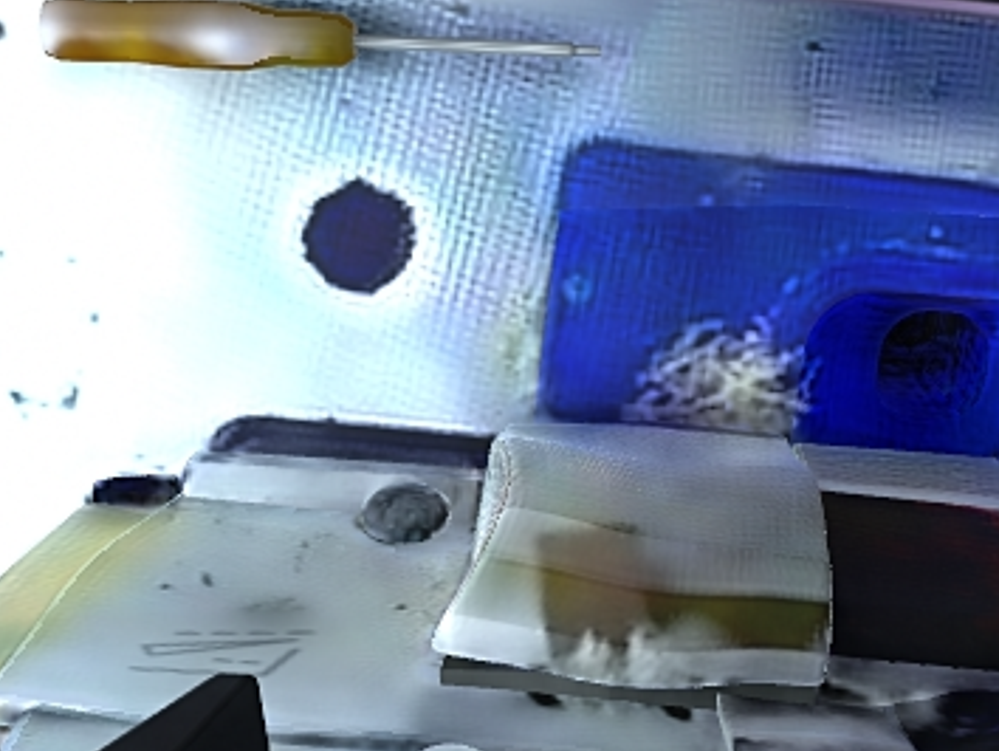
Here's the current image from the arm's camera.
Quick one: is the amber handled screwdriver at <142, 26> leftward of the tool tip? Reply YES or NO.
YES

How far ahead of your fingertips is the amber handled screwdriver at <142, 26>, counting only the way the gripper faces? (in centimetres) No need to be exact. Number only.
26

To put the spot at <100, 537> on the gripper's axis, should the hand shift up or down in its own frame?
down

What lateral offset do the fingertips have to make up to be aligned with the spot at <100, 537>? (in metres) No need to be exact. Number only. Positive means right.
-0.15

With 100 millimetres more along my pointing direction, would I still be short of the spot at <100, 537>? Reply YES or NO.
YES

